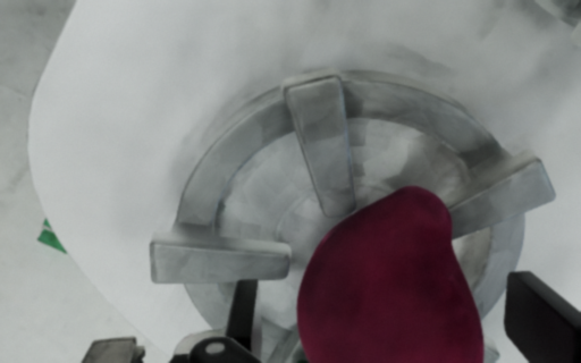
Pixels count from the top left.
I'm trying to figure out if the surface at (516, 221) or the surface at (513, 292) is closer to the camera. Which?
surface at (513, 292)
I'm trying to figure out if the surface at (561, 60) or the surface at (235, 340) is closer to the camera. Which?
surface at (235, 340)
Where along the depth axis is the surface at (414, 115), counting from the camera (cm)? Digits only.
16.4
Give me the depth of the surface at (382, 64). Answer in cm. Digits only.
16.9
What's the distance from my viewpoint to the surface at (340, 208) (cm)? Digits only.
16.5
